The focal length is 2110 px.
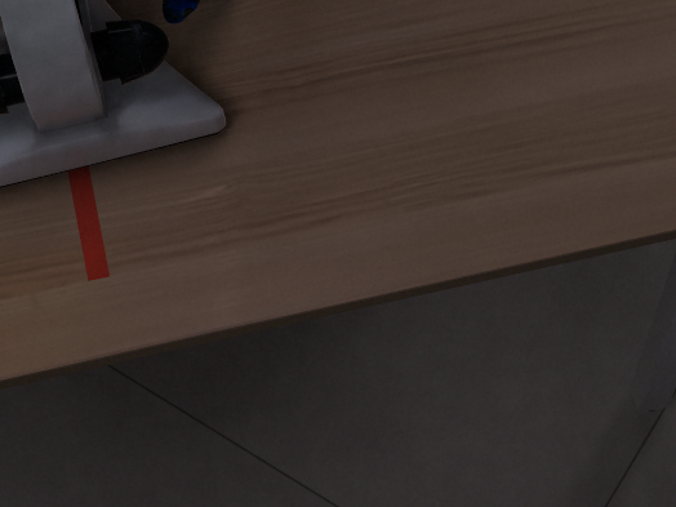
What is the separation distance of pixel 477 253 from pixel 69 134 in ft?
1.244

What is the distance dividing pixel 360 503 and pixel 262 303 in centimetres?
75.4

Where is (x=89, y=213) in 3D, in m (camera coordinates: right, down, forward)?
(-0.224, -0.036, 1.907)

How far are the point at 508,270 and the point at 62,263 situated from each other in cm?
40.0

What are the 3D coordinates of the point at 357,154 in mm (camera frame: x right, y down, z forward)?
(18, -91, 1923)

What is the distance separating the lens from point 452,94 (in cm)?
194.3

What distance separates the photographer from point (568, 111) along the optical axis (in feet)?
6.346

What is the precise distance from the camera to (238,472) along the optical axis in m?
2.592

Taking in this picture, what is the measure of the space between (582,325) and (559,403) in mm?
107

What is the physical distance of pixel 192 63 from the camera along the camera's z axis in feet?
6.432

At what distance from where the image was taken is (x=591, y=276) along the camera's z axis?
2.675 metres

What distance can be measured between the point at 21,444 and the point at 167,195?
31.15 inches

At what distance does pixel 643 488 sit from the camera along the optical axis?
2573mm

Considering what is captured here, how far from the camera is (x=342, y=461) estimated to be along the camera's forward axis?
2594 millimetres

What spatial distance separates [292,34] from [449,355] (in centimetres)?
77.1

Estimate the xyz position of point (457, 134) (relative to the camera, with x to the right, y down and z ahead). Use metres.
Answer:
(0.110, -0.109, 1.928)

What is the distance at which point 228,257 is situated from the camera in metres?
1.889

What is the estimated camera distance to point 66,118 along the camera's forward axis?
6.054ft
